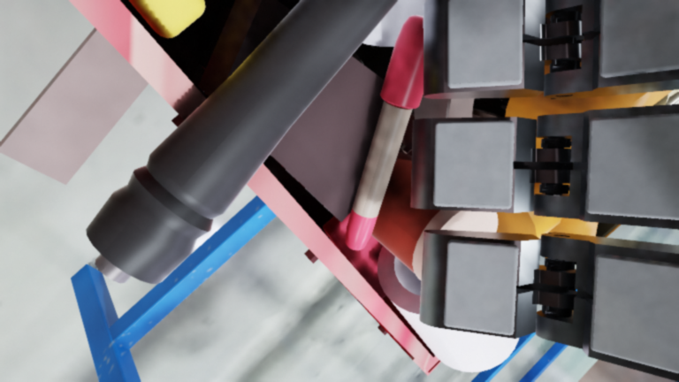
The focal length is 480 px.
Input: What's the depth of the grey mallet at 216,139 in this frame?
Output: I'd say 12.0cm.
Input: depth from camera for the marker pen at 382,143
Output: I'd say 18.4cm.
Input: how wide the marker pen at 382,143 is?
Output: I'd put it at 1.1cm.
